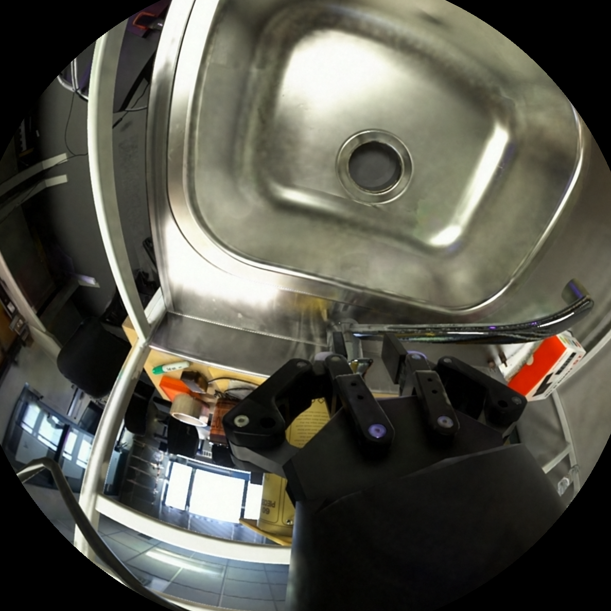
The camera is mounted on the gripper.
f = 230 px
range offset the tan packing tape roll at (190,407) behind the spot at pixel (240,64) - 29.9 centimetres.
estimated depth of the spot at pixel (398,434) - 6.8 centimetres.
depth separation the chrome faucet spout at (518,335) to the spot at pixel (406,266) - 18.9 centimetres.
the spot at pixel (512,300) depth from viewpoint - 25.1 centimetres.
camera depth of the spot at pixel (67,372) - 61.1 centimetres.
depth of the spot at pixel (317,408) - 37.6 centimetres.
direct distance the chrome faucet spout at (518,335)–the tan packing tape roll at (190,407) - 56.6 centimetres.
